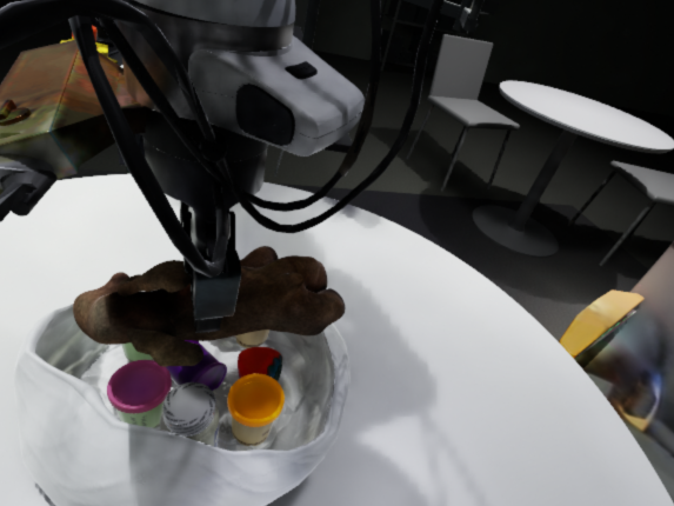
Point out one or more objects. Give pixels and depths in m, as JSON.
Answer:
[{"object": "brown plush animal", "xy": [138, 312], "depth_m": 0.307}, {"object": "orange lid play dough tub", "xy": [249, 439], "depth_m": 0.375}]

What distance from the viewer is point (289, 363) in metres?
0.47

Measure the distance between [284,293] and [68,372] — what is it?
254 mm

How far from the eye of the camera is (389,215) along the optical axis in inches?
89.47

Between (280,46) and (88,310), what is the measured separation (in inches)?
9.77

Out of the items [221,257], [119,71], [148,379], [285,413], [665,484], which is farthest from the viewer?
[665,484]

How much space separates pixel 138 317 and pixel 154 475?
111mm

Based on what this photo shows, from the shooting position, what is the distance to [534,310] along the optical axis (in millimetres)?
1896

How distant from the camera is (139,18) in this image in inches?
5.04

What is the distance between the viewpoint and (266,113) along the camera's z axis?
0.20m

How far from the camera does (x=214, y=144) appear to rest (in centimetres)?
19.8

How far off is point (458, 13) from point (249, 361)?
0.81 meters

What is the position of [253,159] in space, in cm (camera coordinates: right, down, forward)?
(-5.1, -5.6, 25.0)

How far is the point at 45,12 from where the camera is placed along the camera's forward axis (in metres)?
0.10

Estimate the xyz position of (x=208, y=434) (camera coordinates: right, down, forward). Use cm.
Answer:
(-10.3, 14.6, 32.6)

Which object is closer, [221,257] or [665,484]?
[221,257]

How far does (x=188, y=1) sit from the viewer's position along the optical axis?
7.00 inches

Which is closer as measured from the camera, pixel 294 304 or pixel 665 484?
pixel 294 304
